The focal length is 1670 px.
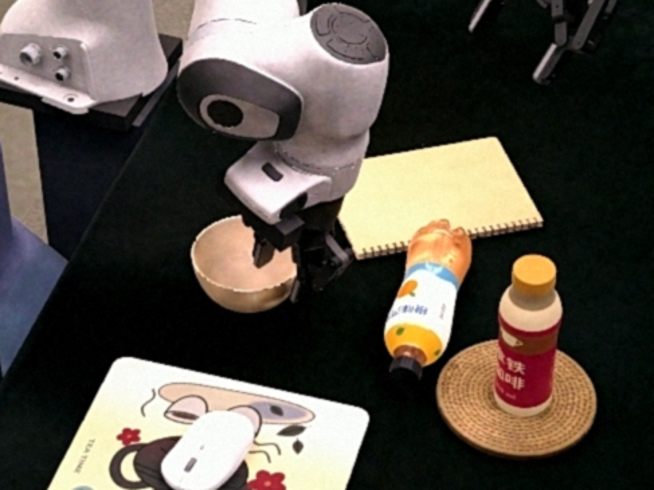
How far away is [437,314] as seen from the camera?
164.7 centimetres

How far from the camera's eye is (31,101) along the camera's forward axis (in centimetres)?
197.4

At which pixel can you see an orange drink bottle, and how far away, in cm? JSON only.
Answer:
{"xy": [434, 279], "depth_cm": 168.2}

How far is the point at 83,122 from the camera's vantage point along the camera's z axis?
1989 mm

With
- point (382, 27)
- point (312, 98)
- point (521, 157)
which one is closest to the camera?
point (312, 98)

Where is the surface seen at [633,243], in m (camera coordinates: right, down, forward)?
(0.334, -0.001, 1.824)

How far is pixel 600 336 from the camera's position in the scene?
1715mm

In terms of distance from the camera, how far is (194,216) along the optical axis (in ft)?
6.040

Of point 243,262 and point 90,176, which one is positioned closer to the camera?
point 243,262

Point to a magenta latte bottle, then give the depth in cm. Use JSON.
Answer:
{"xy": [535, 324], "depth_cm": 152.6}

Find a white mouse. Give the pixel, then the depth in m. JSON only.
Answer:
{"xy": [231, 443], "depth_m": 1.554}

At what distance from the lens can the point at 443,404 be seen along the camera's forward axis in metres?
1.625

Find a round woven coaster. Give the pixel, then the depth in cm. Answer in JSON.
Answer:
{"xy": [540, 439], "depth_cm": 159.4}

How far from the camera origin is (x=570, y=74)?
205.7 centimetres

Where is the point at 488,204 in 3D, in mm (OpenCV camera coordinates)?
(179, -45, 1855)

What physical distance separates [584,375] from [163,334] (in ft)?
1.399

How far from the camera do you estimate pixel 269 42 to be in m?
1.420

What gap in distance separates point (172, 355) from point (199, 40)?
376mm

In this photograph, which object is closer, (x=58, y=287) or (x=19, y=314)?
(x=58, y=287)

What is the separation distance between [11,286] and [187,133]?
0.280 m

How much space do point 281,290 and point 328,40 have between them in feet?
1.176
